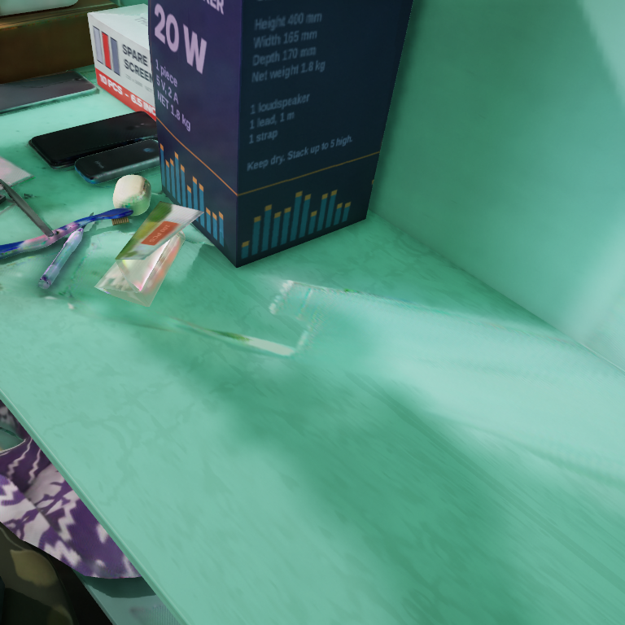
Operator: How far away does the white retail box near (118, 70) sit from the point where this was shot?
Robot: 87.9 cm.
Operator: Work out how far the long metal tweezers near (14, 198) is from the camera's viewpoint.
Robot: 69.8 cm.
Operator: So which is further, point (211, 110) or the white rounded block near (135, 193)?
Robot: The white rounded block near (135, 193).
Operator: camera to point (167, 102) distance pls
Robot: 65.6 cm.
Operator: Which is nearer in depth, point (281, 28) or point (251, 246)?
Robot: Point (281, 28).
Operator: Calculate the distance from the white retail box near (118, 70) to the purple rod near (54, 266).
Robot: 38.9 cm.
